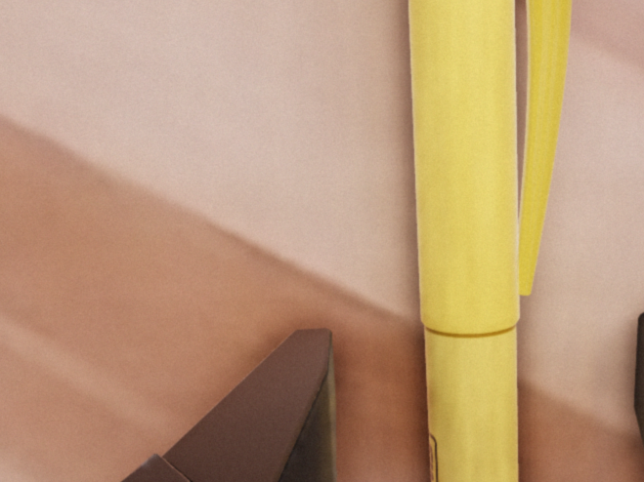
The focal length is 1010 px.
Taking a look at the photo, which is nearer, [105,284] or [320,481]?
[320,481]

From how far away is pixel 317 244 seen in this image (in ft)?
0.369

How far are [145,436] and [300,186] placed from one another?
0.035 meters

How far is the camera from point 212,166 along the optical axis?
11.2 cm

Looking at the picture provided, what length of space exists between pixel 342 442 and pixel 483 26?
0.164ft

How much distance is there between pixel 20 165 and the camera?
11.4 cm

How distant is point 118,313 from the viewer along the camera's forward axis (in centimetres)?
11.6

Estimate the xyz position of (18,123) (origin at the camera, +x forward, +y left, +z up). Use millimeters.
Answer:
(113, 33, 13)

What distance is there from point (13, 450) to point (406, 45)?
6.5cm

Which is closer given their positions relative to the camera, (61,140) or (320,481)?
(320,481)

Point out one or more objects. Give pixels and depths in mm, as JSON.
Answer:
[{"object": "yellow marker", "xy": [488, 450], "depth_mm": 104}]

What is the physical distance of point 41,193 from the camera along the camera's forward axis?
0.114 meters

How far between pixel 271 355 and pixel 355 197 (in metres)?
0.021

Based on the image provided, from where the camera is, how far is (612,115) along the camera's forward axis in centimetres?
10.7

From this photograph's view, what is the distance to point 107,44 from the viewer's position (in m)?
0.111

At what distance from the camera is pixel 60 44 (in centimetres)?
11.1

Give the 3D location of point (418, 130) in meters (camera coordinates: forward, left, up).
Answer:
(0.101, -0.010, 0.011)
